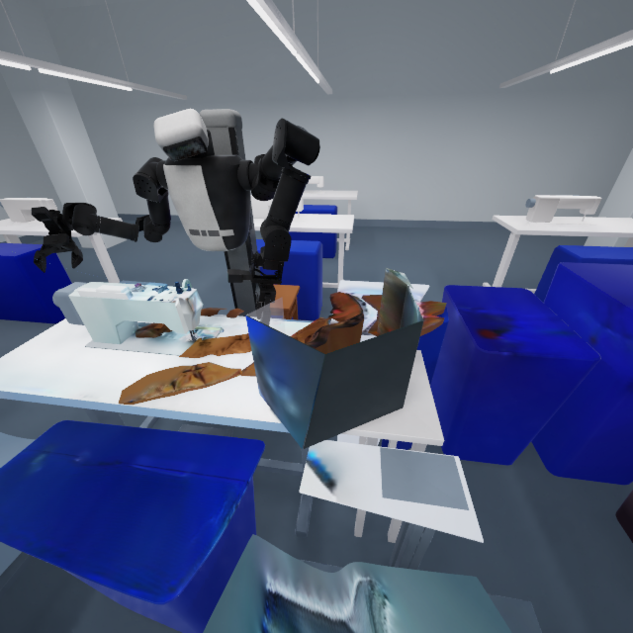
* **sensor-to-sewing machine seen at (x=118, y=315) distance:** 99 cm
* **the folded board screen seen at (x=313, y=391) vs pixel (x=513, y=324) closest:** The folded board screen seen at (x=313, y=391)
* **farther of pixel (x=357, y=380) and pixel (x=442, y=313):** Pixel (x=442, y=313)
